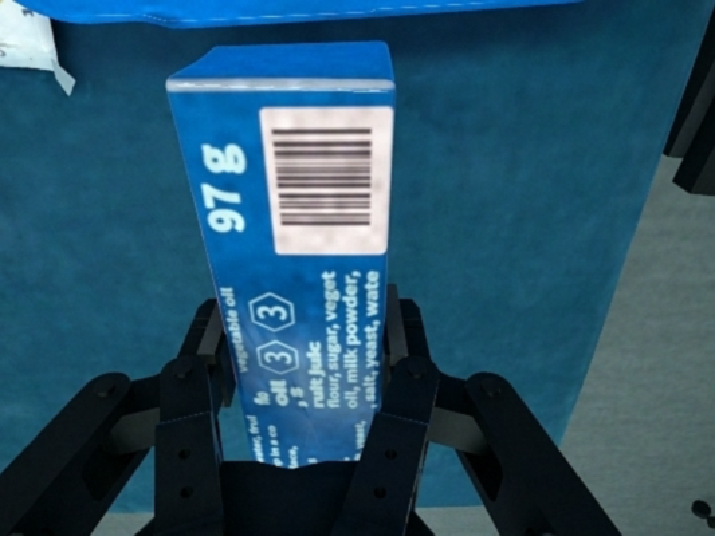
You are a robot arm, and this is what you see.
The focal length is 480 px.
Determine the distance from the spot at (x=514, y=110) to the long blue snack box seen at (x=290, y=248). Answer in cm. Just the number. 21.5
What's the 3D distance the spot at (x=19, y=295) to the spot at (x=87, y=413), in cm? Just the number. 30.1
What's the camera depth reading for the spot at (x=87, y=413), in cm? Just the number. 11.5
